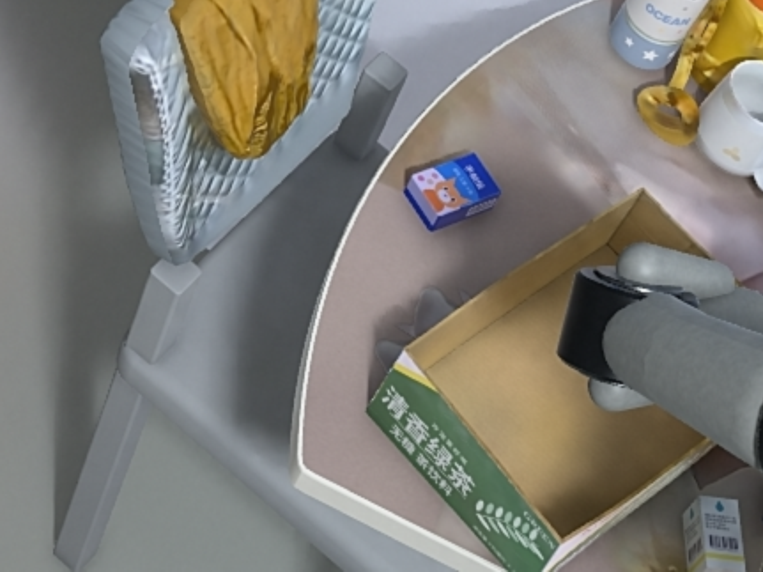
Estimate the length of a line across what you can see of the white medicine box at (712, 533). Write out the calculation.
Actual size ~ 4.8 cm
Opposite edges: (685, 533), (741, 533)
Size in the image = 741 - 685 = 56 px
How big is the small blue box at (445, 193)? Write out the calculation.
Actual size ~ 7.7 cm
Opposite edges: (412, 206), (491, 177)
Size in the image = sqrt((491 - 412)**2 + (206 - 177)**2) = 84 px
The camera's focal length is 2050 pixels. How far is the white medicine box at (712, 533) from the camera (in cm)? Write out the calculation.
Depth = focal length * actual size / size in the image = 2050 * 4.8 / 56 = 175.7 cm
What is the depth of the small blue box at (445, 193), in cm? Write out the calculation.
Depth = focal length * actual size / size in the image = 2050 * 7.7 / 84 = 187.9 cm
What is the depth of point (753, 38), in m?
1.969
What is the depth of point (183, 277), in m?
1.903
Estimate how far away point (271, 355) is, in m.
2.034
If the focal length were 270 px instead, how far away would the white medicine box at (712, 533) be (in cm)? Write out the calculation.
Depth = focal length * actual size / size in the image = 270 * 4.8 / 56 = 23.1 cm
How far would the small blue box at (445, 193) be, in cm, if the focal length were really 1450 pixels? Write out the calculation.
Depth = focal length * actual size / size in the image = 1450 * 7.7 / 84 = 132.9 cm
